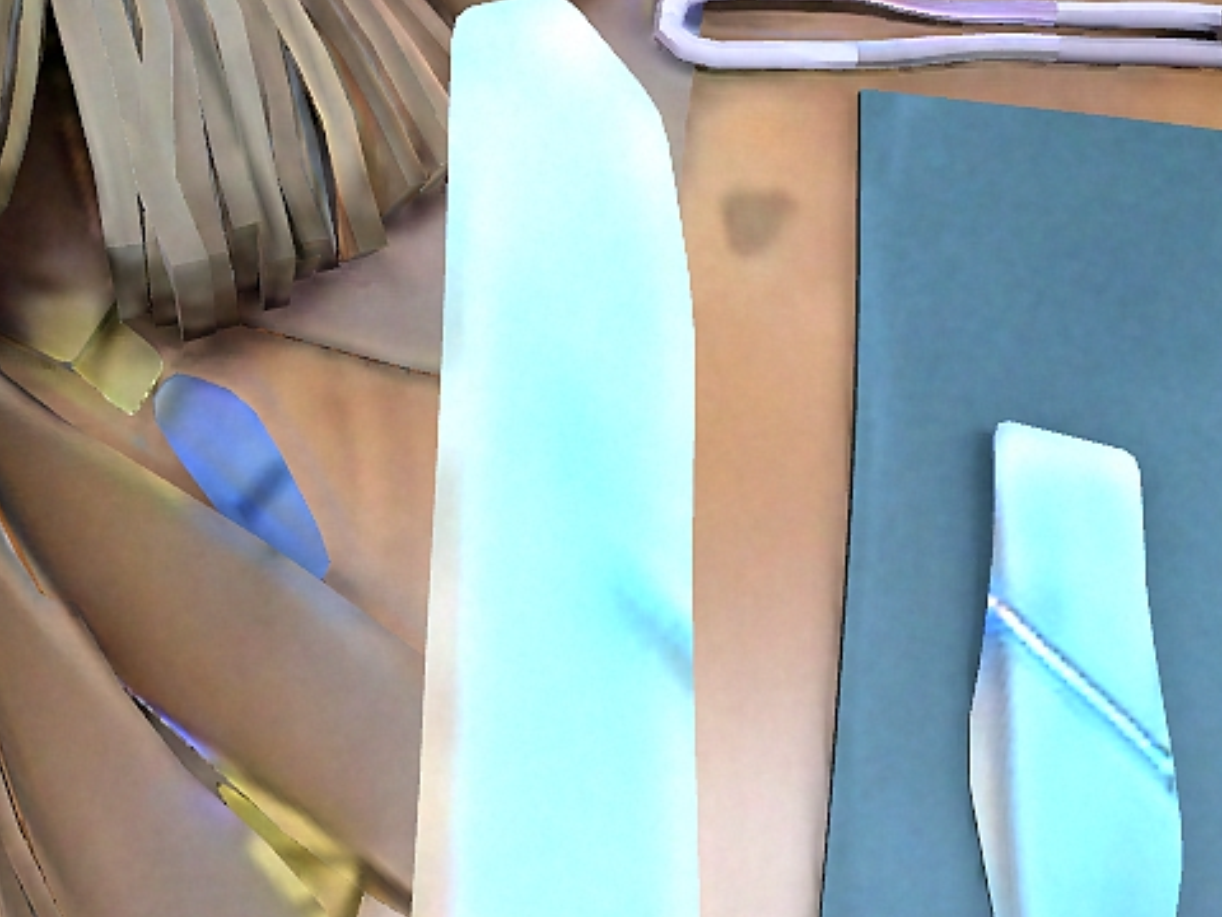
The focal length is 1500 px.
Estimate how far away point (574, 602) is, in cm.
15.5
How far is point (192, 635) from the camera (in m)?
0.24
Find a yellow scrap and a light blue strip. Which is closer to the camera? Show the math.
Yellow scrap: pixel (136, 362), depth ~ 27.1 cm
Light blue strip: pixel (520, 559), depth ~ 15.7 cm
Comparison: 15.7 < 27.1
Closer to the camera: light blue strip
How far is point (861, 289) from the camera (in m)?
0.28
